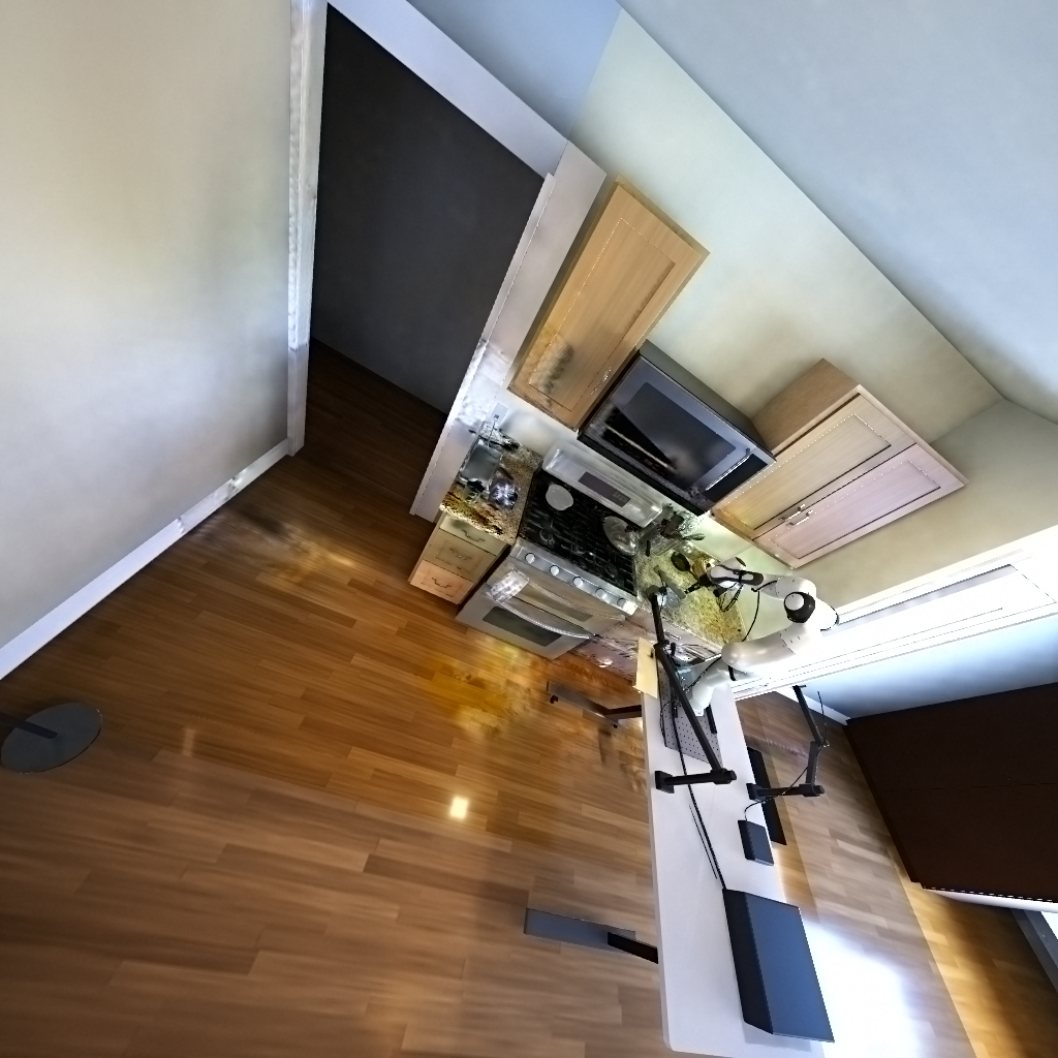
**I need to know which of the drawer at (465, 564) and the microwave door at (657, 440) is farther from the camera.**
drawer

**Tell me if the microwave door at (657, 440) is wider than 0.8 m. Return a boolean.**
False

**I'd like the distance from the camera to the cabinet door at (893, 483). Report lengths in metres. Just the number.**
1.51

